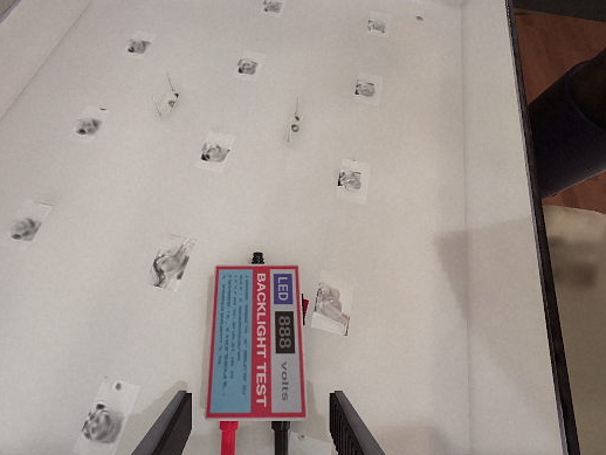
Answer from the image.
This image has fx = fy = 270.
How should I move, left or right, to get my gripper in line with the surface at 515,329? right
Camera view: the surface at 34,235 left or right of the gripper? left
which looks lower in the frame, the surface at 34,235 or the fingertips the fingertips
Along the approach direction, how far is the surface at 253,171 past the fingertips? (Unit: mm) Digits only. 88
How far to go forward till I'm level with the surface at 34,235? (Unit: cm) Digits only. 6.4
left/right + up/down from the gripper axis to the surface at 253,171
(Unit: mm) left 8, up 156
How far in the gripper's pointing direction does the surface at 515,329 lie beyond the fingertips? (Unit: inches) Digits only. 0.9
